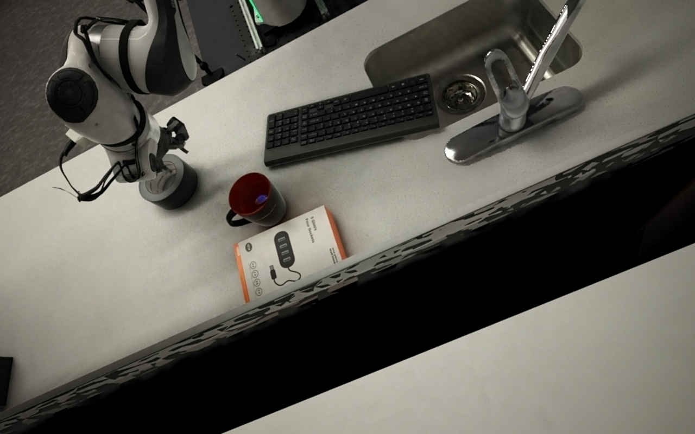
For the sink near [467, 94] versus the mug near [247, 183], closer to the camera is the mug.
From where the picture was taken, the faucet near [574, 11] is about 25 inches away.
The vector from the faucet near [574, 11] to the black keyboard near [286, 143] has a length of 22 inches.
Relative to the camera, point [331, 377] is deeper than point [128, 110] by 36 inches.
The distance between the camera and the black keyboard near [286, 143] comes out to 33 inches.
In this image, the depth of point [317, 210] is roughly 29 inches.
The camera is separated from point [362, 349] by 60 inches.
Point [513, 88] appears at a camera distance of 25 inches.
